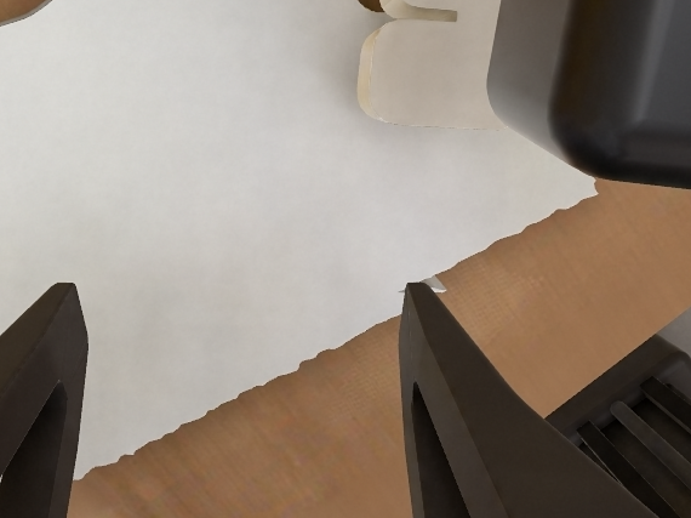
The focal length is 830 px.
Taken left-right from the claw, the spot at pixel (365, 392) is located 3 centimetres right.
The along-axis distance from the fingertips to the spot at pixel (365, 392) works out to 7 centimetres.
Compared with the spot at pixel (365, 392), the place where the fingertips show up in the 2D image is higher.
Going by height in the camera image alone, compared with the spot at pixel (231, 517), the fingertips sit higher.
